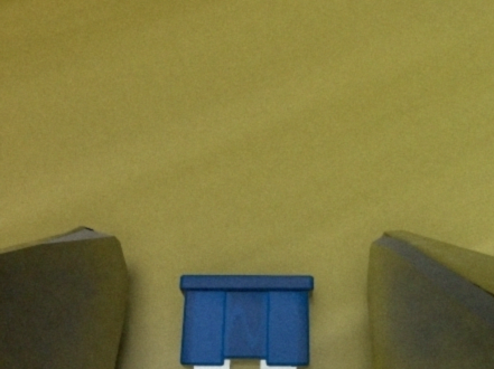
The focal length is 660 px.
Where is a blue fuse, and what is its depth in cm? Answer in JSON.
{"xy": [233, 306], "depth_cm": 9.5}
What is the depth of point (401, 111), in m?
0.119
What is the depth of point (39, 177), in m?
0.111
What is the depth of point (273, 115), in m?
0.118
